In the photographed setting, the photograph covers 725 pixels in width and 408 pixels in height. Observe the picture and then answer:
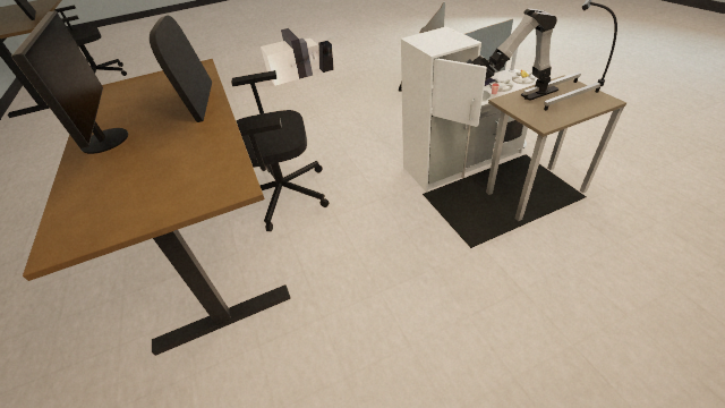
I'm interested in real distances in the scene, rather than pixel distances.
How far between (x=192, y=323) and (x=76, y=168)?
2.809 feet

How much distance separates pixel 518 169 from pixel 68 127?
7.799 ft

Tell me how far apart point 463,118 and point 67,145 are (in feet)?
6.280

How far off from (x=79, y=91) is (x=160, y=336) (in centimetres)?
113.6

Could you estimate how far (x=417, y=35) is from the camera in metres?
1.960

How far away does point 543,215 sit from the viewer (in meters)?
2.090

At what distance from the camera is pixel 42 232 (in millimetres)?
1260

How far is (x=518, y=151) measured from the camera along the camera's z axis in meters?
2.532

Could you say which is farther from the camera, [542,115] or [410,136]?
[410,136]

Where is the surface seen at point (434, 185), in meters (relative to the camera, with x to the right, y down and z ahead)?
(0.466, -0.121, 2.344)

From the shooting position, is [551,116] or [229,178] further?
[551,116]

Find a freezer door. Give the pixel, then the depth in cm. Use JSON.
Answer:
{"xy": [462, 82], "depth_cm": 173.8}

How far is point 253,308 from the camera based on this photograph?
178.1 centimetres

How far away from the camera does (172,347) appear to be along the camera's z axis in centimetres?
169.9

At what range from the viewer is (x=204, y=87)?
1916mm

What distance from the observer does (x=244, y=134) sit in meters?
1.725

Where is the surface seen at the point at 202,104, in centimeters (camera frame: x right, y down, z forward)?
(-79.8, -49.3, 180.1)

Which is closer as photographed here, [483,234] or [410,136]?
[483,234]
